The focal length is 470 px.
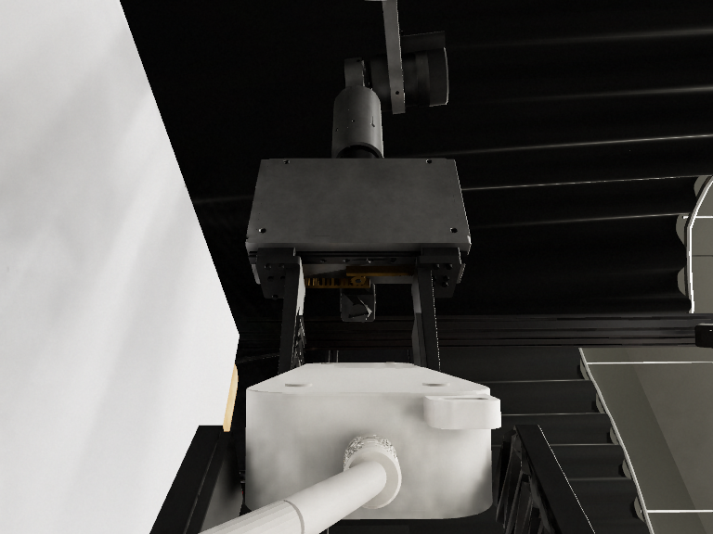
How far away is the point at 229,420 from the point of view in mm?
635

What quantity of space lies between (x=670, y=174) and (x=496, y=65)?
763 millimetres

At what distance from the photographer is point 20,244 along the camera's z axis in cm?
21.7

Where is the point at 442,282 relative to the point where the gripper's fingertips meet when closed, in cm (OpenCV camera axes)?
(5.2, -4.6, 17.0)

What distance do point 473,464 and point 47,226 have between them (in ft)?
0.756

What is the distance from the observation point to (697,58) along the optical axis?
1.435 metres

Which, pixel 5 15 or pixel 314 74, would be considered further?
pixel 314 74

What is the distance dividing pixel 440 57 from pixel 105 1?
10.22 inches

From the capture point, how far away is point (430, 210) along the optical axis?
311mm

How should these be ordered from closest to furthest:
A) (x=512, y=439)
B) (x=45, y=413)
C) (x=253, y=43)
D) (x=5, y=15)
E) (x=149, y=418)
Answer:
1. (x=512, y=439)
2. (x=5, y=15)
3. (x=45, y=413)
4. (x=149, y=418)
5. (x=253, y=43)

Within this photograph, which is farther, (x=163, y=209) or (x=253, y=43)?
(x=253, y=43)

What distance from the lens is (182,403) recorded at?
41.5 centimetres

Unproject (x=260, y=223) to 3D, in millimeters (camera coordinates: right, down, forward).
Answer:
(-62, -28, 303)

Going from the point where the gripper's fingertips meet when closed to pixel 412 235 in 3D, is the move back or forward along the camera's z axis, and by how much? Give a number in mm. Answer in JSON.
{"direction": "forward", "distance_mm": 165}

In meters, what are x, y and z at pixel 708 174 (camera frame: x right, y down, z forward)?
(1.237, -0.324, 1.648)

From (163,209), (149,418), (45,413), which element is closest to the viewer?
(45,413)

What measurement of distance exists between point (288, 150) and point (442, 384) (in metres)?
1.446

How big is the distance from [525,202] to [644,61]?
1.840 ft

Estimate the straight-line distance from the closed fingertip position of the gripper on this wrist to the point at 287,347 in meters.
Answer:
0.131

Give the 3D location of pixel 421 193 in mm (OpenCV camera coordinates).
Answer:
(45, -51, 321)

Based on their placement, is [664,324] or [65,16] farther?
[664,324]

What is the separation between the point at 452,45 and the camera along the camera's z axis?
1.363 m

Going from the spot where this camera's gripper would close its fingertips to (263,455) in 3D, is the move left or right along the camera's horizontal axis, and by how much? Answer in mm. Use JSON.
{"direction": "left", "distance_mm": 27}

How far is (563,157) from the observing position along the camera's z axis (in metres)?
1.622

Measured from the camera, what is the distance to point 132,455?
1.057 ft

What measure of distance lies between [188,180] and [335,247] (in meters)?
1.364

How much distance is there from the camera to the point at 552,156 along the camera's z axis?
5.304 ft
